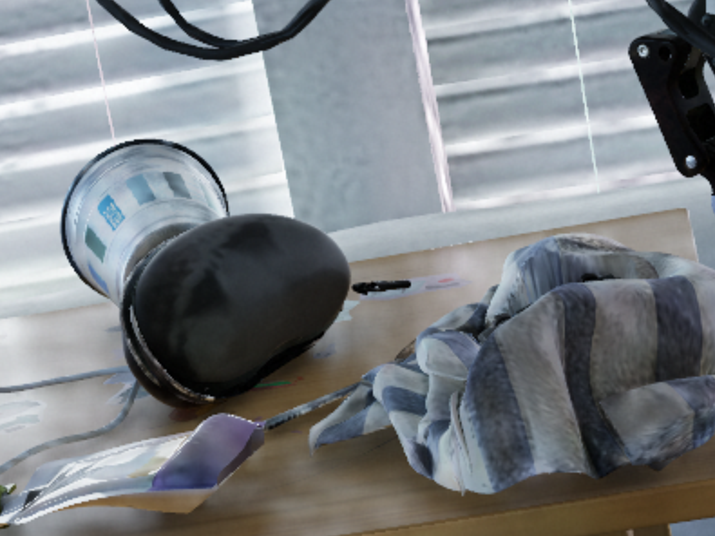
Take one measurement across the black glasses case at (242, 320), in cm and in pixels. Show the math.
Real size: about 8.1 cm
Edges: (182, 232), (276, 369)
Apparent size = sqrt((276 - 182)^2 + (369 - 232)^2) = 166 px
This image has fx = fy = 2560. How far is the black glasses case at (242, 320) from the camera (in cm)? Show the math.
Distance from the camera = focal length * real size / apparent size = 2560 * 8.1 / 166 = 124.9 cm
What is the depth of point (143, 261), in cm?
124.6
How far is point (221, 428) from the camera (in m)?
1.057
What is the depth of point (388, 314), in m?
1.340
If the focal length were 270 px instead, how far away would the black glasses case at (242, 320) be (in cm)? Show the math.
Distance from the camera = focal length * real size / apparent size = 270 * 8.1 / 166 = 13.2 cm
